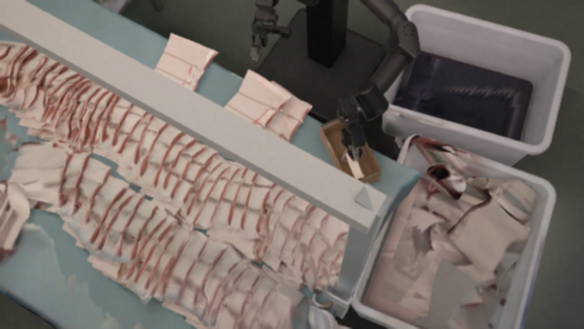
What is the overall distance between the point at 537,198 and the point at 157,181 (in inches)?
63.24

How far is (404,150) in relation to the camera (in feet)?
8.493

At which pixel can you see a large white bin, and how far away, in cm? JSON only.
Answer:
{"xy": [533, 251], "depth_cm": 242.1}

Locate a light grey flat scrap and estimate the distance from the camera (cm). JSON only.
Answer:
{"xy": [465, 291], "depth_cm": 259.1}

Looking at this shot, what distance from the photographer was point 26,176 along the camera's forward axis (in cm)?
239.1

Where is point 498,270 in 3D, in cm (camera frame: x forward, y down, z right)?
(257.8, 45.7, 88.9)

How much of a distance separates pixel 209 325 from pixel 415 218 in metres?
1.084

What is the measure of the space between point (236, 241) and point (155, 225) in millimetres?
314

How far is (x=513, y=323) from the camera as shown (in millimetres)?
2348

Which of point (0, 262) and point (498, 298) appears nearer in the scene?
point (0, 262)

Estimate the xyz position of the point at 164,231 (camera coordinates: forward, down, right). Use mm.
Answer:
(2255, 253, -479)

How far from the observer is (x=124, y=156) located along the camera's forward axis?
2.399 meters

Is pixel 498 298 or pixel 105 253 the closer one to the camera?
pixel 105 253

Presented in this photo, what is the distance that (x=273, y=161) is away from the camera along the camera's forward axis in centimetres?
103.8

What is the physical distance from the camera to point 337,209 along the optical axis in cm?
100.2

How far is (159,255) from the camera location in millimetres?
2231

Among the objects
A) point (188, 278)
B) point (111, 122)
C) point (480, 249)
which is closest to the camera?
point (188, 278)

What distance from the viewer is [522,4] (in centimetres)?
360.3

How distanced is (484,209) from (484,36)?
78.3 cm
